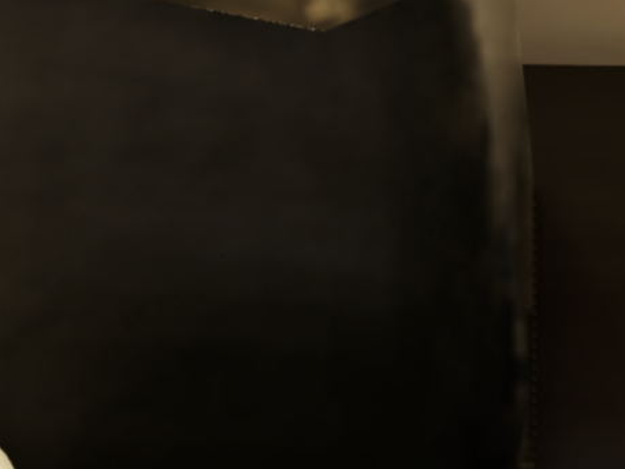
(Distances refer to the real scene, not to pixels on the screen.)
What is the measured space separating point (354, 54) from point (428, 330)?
2.75 inches

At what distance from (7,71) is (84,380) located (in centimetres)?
7.7

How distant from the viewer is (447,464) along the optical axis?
0.908 metres

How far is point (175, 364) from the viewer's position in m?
0.888

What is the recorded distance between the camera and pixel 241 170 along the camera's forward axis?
85.3 cm

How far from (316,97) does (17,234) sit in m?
0.063

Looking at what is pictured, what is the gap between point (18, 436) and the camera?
2.962 ft

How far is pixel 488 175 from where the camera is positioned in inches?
34.51

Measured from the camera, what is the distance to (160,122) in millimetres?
845

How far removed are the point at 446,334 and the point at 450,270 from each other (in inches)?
0.59

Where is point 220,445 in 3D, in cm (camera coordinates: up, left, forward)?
(-3.9, 1.7, 90.3)

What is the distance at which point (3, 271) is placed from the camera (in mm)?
872

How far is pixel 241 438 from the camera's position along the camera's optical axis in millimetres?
902

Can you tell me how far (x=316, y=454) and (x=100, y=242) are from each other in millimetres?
67

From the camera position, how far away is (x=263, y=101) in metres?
0.841

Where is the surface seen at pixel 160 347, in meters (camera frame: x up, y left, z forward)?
(-0.020, 0.027, 0.885)

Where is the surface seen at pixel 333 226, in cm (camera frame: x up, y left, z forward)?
(0.1, -0.4, 86.2)

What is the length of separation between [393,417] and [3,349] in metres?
0.072
